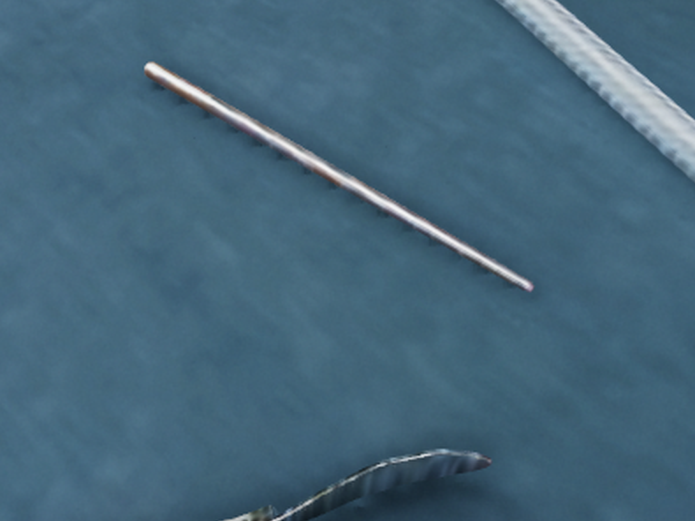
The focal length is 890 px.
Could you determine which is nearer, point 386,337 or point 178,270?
point 386,337

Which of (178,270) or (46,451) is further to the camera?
(178,270)

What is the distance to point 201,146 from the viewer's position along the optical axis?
13.25 inches

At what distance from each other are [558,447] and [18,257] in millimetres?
205

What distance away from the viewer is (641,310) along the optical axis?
27.2 cm

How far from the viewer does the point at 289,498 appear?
0.883ft

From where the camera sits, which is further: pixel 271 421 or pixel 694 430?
pixel 271 421

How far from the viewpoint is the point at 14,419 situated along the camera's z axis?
301 millimetres

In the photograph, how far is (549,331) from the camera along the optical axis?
27.5 cm

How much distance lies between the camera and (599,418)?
261 mm

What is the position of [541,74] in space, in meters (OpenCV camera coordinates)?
(0.069, -0.066, 0.319)

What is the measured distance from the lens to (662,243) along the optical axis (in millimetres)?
280

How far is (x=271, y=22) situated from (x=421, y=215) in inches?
4.45

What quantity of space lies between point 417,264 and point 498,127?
59 mm

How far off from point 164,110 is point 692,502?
0.231 meters

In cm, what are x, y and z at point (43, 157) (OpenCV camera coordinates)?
(-12.1, -4.1, 35.1)

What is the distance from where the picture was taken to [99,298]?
1.035 ft
